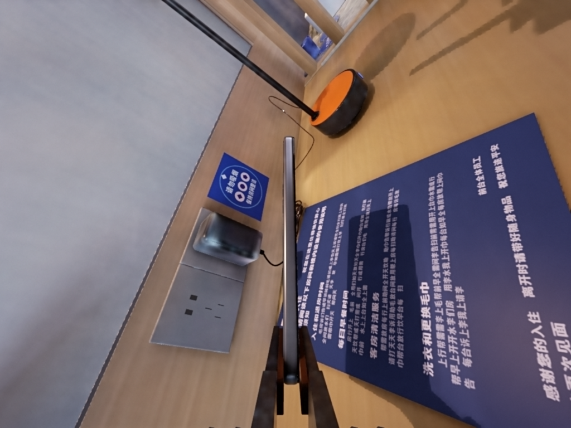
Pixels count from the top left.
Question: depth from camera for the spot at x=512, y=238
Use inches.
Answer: Depth: 5.9 in.

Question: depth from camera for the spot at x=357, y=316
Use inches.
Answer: Depth: 8.6 in.

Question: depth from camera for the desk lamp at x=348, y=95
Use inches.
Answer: Depth: 13.3 in.

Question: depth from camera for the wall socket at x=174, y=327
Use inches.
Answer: Depth: 9.5 in.

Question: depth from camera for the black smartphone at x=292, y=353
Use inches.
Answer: Depth: 4.5 in.

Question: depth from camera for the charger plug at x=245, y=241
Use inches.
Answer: Depth: 11.1 in.

